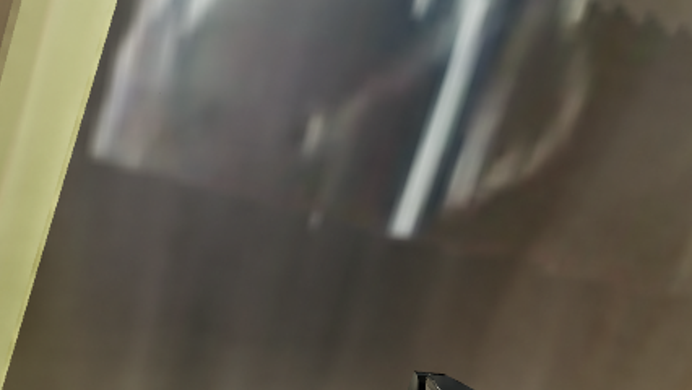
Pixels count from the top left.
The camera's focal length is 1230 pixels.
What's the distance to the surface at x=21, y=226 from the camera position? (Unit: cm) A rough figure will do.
14 cm
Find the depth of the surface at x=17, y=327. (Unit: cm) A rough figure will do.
14 cm
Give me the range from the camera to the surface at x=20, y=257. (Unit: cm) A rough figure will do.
14 cm
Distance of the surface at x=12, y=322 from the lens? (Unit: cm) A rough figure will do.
14 cm
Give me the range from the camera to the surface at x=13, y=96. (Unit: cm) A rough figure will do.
13 cm
